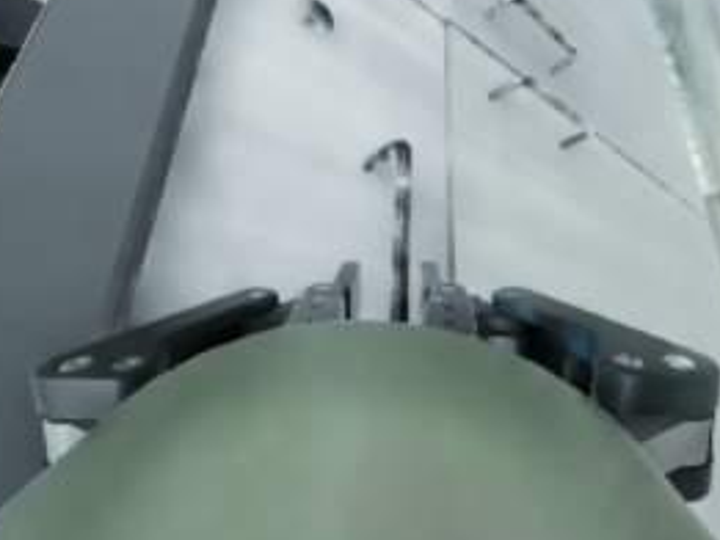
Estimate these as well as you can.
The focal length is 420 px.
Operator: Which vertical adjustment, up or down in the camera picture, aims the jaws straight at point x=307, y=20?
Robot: up
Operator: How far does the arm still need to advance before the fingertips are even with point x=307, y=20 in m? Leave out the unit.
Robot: 0.063
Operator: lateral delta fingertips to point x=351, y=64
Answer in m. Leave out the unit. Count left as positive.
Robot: 0.023
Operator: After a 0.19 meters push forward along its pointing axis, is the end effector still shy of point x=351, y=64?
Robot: no
